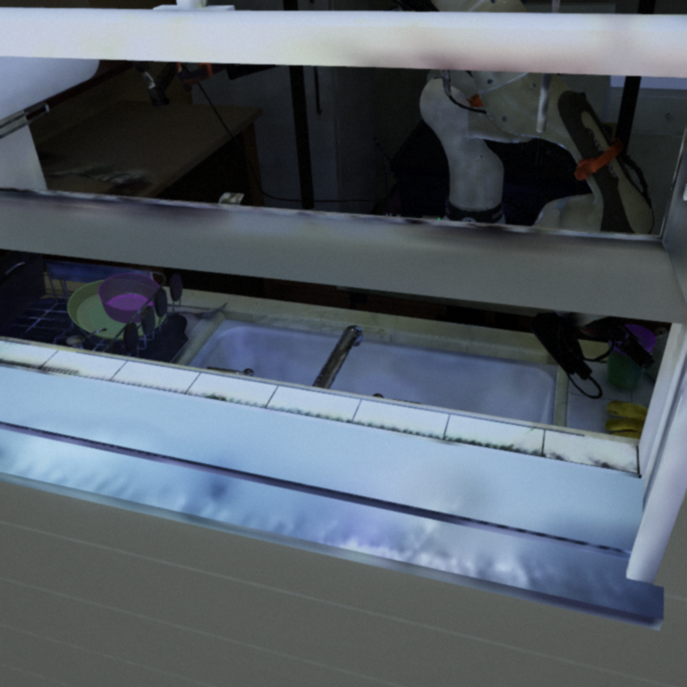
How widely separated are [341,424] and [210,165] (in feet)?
6.279

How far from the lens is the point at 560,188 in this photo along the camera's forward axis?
1.614m

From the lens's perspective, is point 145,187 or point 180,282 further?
point 145,187

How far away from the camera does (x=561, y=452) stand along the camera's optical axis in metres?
0.778

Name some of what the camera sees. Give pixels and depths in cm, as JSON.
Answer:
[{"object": "window sash", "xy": [561, 263], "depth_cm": 60.3}, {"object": "faucet spout", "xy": [330, 367], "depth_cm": 106.8}]

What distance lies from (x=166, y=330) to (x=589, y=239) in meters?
1.047

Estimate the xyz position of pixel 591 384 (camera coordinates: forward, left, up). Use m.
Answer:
(1.299, -0.460, -0.075)

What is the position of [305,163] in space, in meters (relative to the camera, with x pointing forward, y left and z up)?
(1.861, 0.101, 0.479)

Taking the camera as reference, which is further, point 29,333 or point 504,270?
point 29,333

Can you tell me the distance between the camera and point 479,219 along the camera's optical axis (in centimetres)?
146.6

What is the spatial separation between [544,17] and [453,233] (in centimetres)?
19.6

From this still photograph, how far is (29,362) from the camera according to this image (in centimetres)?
95.8

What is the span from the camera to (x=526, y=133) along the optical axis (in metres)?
1.042

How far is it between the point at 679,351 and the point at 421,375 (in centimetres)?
82.0

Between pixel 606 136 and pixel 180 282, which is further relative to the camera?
pixel 180 282

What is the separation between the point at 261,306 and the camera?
155.1 cm

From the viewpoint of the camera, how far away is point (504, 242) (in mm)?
608

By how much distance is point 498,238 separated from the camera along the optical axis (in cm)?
60.9
